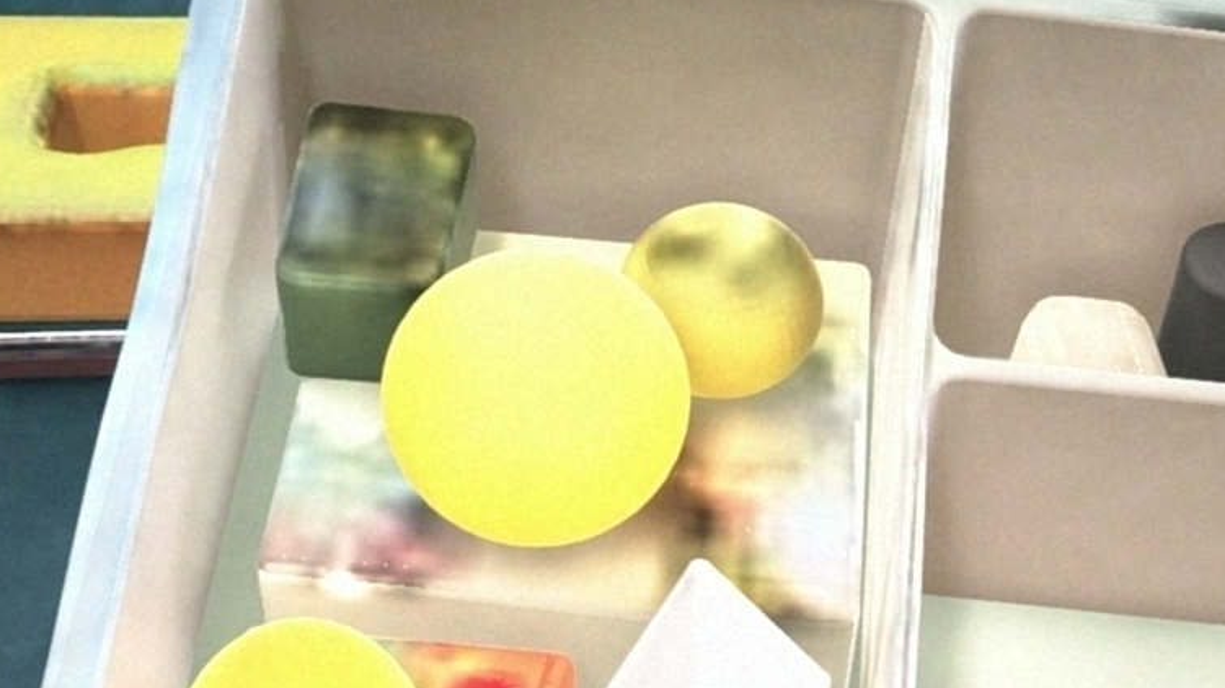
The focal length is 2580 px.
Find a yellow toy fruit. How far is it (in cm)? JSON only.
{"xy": [526, 457], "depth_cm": 26.9}
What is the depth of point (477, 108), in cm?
31.6
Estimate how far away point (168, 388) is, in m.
0.27
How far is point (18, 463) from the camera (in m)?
0.56
